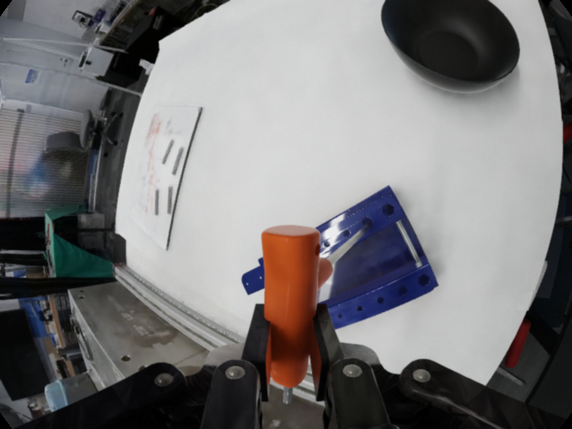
Comparing the point at 498,360 with the small whiteboard at 153,170, the nearer to the camera is the point at 498,360.
Checking the point at 214,94 against the point at 529,252, the farther from the camera turns out to be the point at 214,94.
The z-distance from the camera to the point at 153,393 is 40 mm.
